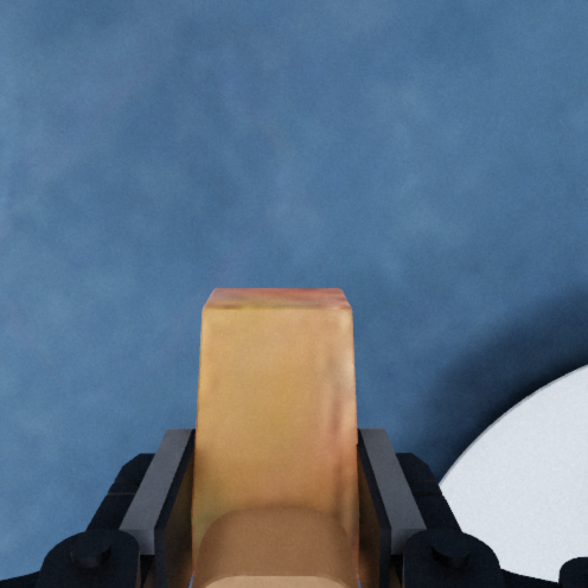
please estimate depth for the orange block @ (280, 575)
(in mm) 90 millimeters
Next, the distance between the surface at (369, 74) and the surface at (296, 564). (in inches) 5.8 inches
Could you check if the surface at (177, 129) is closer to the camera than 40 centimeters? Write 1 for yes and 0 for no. 1
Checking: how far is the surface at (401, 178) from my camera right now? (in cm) 19.3 centimeters
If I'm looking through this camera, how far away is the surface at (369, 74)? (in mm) 185 millimeters
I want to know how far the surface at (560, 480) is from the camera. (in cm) 21.4 centimeters
